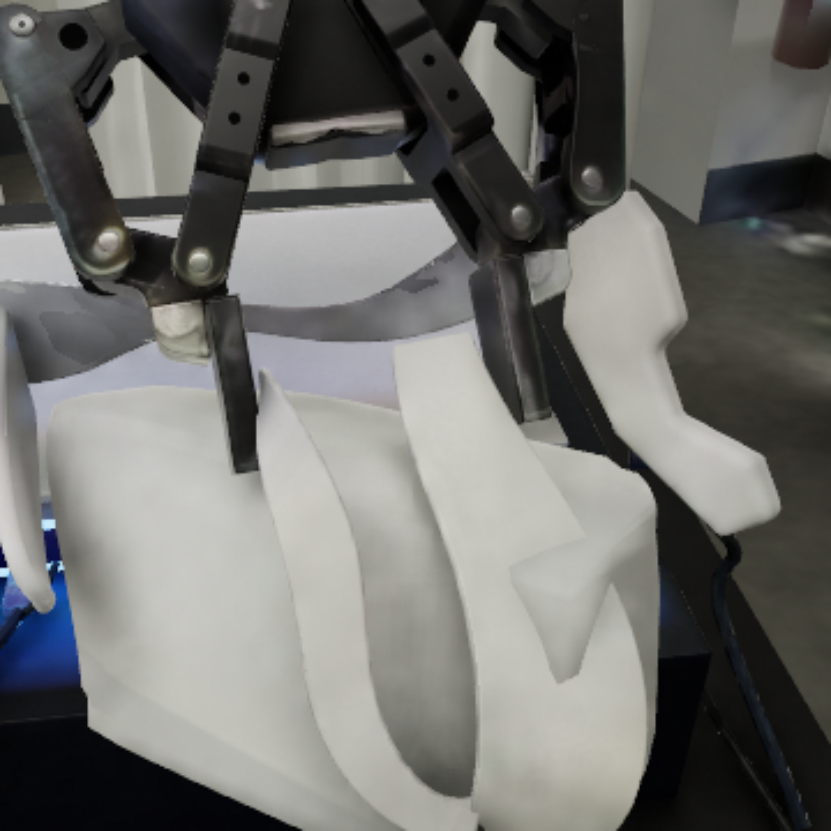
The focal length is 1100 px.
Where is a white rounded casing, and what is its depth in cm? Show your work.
Location: (252, 663)
Endpoints: (66, 581), (660, 581)
Size in the image = 660 − 66 = 594 px
Physical size ≈ 15.0 cm
Distance = focal length × physical size ÷ size in the image = 1100 × 15.0 ÷ 594 = 27.8 cm
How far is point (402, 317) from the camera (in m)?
0.35
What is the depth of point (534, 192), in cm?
24.7
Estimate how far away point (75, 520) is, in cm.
28.6
